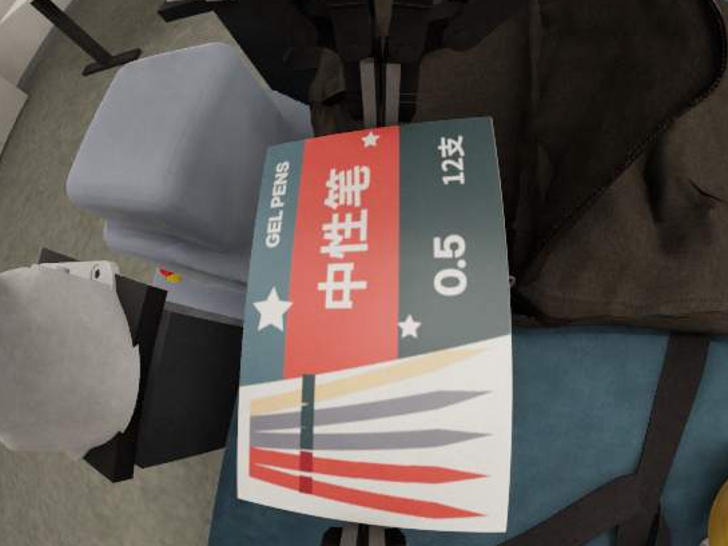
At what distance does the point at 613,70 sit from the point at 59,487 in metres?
2.157

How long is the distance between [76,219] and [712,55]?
2068 mm

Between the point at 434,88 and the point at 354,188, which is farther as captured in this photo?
the point at 434,88

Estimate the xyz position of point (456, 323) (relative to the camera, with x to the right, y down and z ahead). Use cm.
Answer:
(2.9, 1.6, 12.1)

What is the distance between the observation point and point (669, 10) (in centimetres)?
9.5

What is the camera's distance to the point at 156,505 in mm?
1079

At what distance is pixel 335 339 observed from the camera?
132 mm

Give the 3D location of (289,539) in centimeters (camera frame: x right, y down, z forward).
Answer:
(-5.3, 18.3, 22.3)

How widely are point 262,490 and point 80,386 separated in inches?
7.28

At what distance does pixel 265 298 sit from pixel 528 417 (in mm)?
166

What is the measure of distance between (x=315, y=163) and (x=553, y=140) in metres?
0.124

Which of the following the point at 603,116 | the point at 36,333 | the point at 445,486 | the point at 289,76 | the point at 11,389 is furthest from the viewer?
the point at 289,76

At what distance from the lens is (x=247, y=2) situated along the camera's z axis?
0.102 m

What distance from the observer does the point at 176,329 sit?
298mm

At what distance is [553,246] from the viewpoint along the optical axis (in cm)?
16.0

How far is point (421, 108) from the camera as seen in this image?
0.266m

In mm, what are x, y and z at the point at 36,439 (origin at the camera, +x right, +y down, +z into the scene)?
(-243, 123, 199)

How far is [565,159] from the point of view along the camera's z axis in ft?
0.538

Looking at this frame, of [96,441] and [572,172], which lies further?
[96,441]

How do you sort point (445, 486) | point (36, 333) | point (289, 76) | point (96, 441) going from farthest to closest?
point (289, 76) → point (96, 441) → point (36, 333) → point (445, 486)

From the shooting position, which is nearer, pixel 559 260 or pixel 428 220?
pixel 428 220

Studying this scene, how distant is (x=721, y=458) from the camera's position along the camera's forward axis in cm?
15.9

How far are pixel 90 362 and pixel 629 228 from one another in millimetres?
348
